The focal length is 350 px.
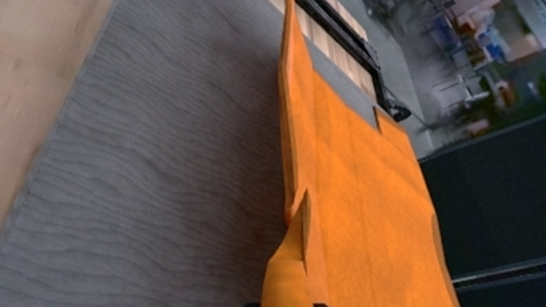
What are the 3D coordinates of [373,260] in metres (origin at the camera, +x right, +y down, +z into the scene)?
(0.090, 0.095, 0.325)

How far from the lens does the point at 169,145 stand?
202 mm

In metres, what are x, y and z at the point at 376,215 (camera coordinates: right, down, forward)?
(0.104, 0.061, 0.363)

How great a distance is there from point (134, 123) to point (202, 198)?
2.27 inches

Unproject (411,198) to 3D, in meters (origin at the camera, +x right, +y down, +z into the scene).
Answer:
(0.178, 0.057, 0.460)

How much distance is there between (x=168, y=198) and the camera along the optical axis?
18.9cm

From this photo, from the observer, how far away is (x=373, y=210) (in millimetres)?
363

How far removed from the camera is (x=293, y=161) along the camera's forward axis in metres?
0.134

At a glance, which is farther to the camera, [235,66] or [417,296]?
[417,296]

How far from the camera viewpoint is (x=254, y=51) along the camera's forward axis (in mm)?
309

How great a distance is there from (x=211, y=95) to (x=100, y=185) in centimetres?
10.5

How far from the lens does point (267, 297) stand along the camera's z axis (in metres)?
0.085

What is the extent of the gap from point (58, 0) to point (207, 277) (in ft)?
0.787

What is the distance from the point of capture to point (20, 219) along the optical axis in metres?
0.136

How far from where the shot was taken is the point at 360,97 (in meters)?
0.473

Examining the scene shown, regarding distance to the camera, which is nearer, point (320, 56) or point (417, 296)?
point (417, 296)

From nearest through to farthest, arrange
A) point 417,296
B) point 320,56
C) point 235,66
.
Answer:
point 235,66, point 417,296, point 320,56

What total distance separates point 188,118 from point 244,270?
9.9 cm

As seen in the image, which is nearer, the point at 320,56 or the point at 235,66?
the point at 235,66

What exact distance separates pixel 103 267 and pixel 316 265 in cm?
12.6

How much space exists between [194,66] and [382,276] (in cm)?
24.5

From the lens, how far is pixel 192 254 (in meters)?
0.189

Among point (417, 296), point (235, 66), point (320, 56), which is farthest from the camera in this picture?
point (320, 56)
